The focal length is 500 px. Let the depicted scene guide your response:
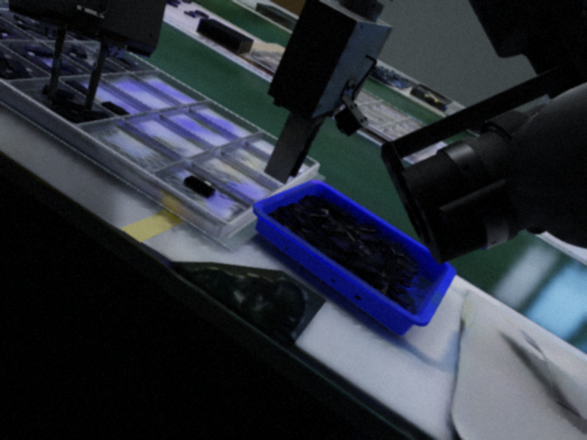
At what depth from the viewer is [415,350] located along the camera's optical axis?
0.496 m

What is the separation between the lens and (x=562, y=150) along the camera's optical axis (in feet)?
0.577

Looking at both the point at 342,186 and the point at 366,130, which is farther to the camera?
the point at 366,130

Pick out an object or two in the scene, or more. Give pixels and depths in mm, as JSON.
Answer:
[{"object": "dark flat sheet", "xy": [245, 290], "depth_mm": 455}, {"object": "black rectangular block", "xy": [242, 46], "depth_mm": 1210}, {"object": "blue bin", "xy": [345, 262], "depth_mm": 537}]

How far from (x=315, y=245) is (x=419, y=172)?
0.881 feet

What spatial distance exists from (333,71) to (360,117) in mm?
90

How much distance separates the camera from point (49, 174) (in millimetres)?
480

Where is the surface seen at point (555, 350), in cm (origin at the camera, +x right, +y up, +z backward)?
(32.7, -16.3, -62.1)

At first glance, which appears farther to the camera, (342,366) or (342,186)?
(342,186)

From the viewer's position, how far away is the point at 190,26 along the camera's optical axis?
1.282 meters

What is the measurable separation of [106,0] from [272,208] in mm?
295

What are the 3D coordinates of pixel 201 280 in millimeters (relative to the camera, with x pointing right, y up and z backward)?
(-82, -53, -440)

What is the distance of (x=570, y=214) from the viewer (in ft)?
0.594

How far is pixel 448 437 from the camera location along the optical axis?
16.17 inches

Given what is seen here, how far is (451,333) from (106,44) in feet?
1.667

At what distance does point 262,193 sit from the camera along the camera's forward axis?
1.983 ft

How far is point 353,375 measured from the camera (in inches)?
16.74

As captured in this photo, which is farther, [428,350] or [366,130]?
[366,130]
